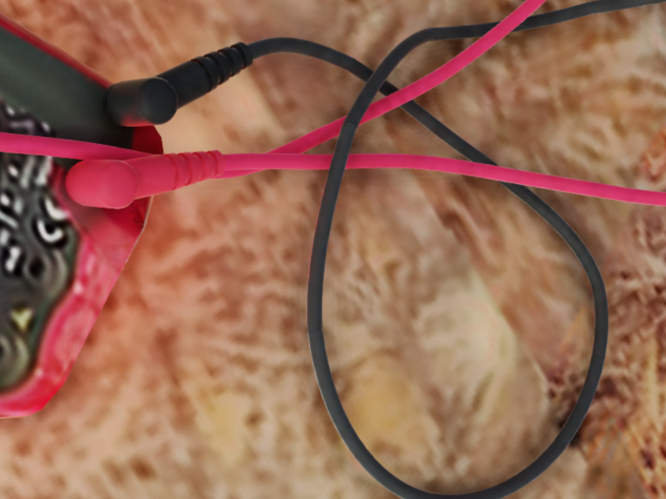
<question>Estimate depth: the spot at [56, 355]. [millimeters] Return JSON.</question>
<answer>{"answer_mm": 175}</answer>
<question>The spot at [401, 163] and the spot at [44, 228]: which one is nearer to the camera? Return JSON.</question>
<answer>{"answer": "spot at [44, 228]"}</answer>
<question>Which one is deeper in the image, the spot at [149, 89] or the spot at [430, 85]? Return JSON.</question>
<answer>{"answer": "spot at [430, 85]"}</answer>
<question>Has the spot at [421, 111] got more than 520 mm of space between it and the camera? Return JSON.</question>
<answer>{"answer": false}</answer>
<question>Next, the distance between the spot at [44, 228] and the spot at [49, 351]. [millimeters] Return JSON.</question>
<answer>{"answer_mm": 25}</answer>
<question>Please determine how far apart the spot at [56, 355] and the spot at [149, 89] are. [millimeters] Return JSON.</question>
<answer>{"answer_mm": 58}</answer>
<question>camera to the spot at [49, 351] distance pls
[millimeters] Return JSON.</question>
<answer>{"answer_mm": 173}</answer>
